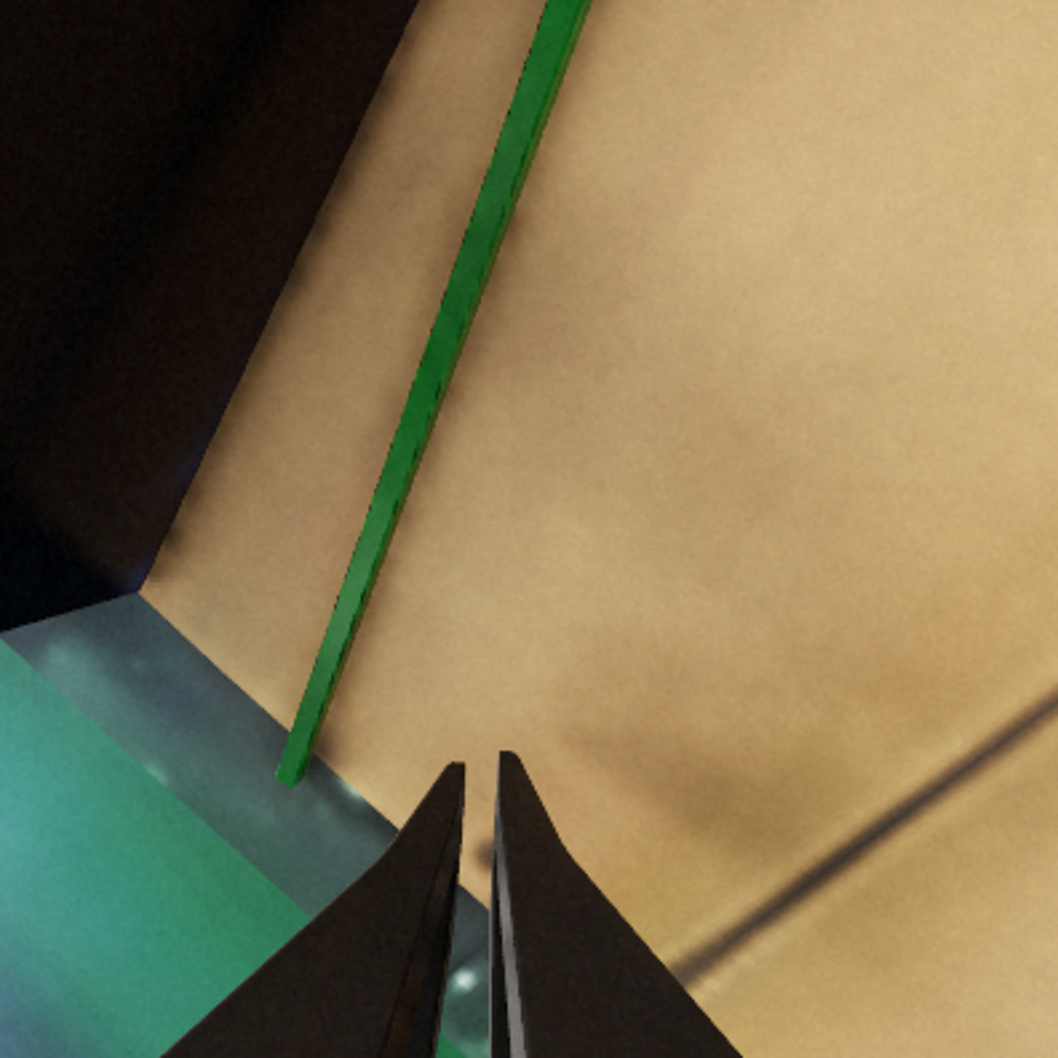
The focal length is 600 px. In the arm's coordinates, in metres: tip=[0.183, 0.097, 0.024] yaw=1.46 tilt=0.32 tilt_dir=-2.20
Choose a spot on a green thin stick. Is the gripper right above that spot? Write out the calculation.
Green thin stick: at (516, 140)
Going straight down, the gripper lands at: (513, 726)
Offset right in the picture ~ -0.005 m
Offset up in the picture ~ 0.108 m
Picture right, in the arm's axes = (cos(yaw), sin(yaw)) = (cos(1.46), sin(1.46)) = (0.111, 0.994)
Picture up, in the arm's axes = (-sin(yaw), cos(yaw)) = (-0.994, 0.111)
Move = offset right * picture right + offset up * picture up = -0.005 * (0.111, 0.994) + 0.108 * (-0.994, 0.111) = (-0.108, 0.007) m
New position = tip + move = (0.183, 0.097) + (-0.108, 0.007) = (0.075, 0.104) m
Length of the move = sqrt((-0.108)**2 + 0.007**2) = 0.108 m
Lined up (within 0.02 m)? 0.108 >= 0.02, so no
